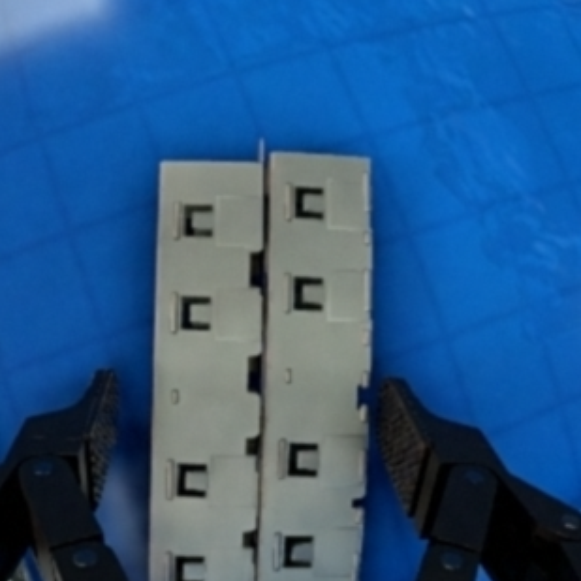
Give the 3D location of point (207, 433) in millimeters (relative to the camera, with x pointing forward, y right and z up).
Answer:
(158, -21, -36)

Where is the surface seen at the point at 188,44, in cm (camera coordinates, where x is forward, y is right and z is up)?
(19.0, -3.0, 7.8)

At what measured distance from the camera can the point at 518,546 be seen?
113 mm

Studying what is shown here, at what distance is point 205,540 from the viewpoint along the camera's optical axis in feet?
0.503

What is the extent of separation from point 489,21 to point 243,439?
16.5 cm

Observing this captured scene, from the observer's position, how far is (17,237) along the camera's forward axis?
17.4cm

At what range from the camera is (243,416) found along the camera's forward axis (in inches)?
6.28

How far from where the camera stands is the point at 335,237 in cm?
17.0

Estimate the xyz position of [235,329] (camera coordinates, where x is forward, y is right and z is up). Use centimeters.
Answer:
(16.2, -1.4, -1.0)

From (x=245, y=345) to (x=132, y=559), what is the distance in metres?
0.070

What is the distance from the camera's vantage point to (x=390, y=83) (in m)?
0.197

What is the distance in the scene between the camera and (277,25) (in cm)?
19.5

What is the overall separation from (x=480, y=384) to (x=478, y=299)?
0.025 metres

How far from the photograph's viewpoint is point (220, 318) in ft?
0.532

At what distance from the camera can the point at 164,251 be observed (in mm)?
163

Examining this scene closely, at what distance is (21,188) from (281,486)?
11.4cm
